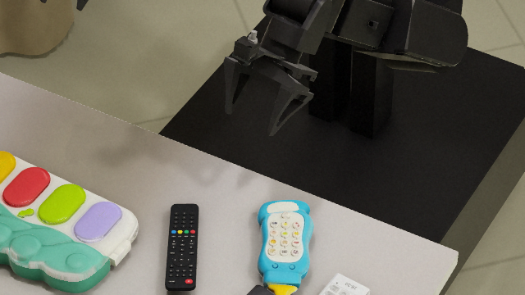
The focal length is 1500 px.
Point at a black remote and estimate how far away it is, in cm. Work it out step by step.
Position in the image: (180, 233)
Opposite edges: (167, 246), (197, 248)
Apparent size = √((197 - 167)² + (248 - 246)²) = 30 px
Physical size ≈ 4.1 cm
Distance from the camera = focal length × physical size / apparent size = 1500 × 4.1 / 30 = 205.0 cm
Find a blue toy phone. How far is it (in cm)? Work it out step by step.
Position in the image: (278, 236)
Opposite edges: (261, 247), (308, 247)
Apparent size = 308 - 261 = 47 px
Physical size ≈ 6.3 cm
Distance from the camera = focal length × physical size / apparent size = 1500 × 6.3 / 47 = 201.1 cm
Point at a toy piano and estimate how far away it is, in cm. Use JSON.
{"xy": [86, 243], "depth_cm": 201.4}
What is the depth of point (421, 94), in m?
3.02
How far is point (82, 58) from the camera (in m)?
3.49
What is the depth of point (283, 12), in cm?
199.4
